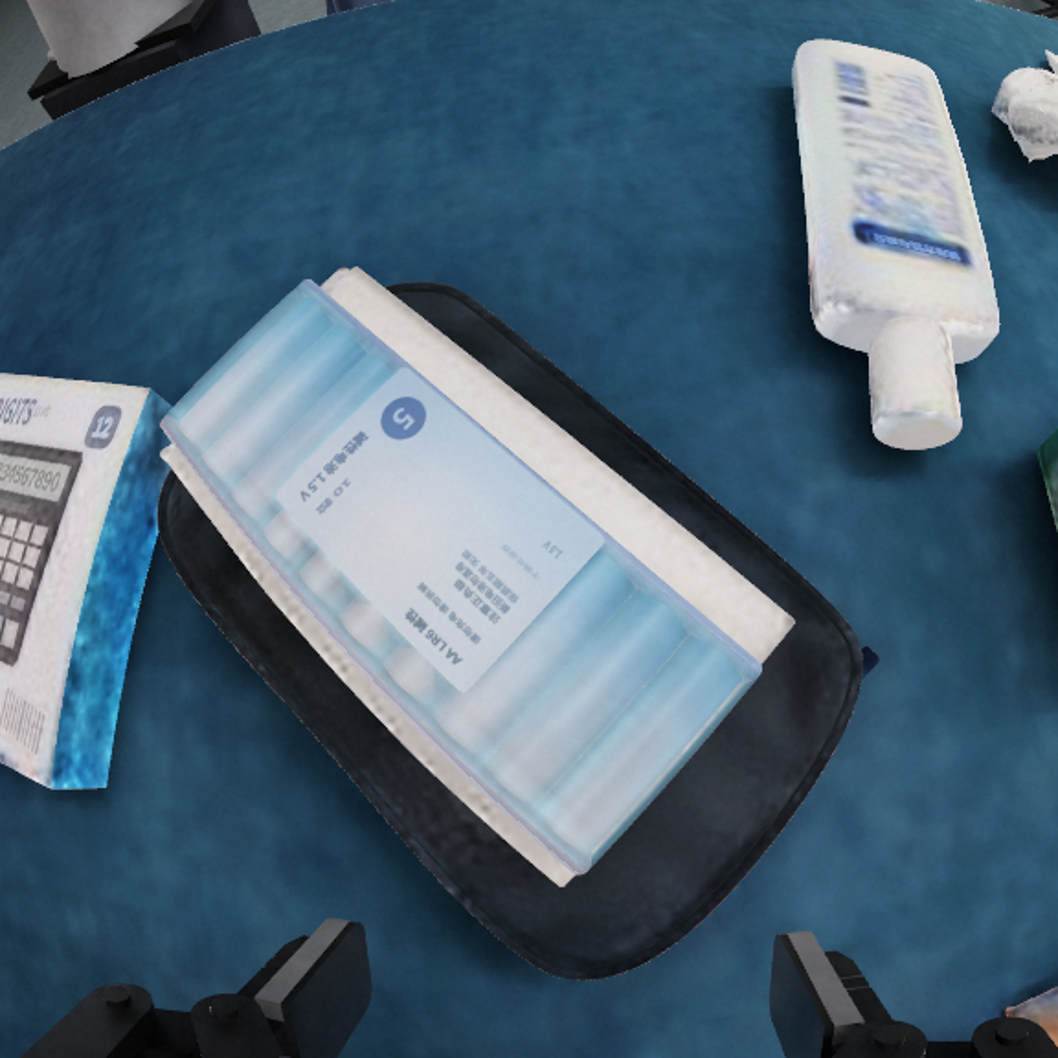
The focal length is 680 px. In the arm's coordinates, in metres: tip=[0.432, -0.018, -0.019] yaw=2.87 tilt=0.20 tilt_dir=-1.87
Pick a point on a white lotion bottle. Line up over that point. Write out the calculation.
White lotion bottle: at (891, 186)
Where the gripper would land: (573, 932)
Offset right in the image ≈ 0.116 m
Offset up in the image ≈ 0.243 m
Image right, in the arm's axes = (cos(yaw), sin(yaw)) = (cos(2.87), sin(2.87)) = (-0.963, 0.268)
Image up, in the arm's axes = (-sin(yaw), cos(yaw)) = (-0.268, -0.963)
Move = offset right · image right + offset up · image up = 0.116 · (-0.963, 0.268) + 0.243 · (-0.268, -0.963) = (-0.177, -0.203) m
Goal = tip + move = (0.432, -0.018) + (-0.177, -0.203) = (0.255, -0.221) m
Distance to move = √((-0.177)² + (-0.203)²) = 0.269 m
Lined up before the move (within 0.02 m)? 0.269 ≥ 0.02, so no
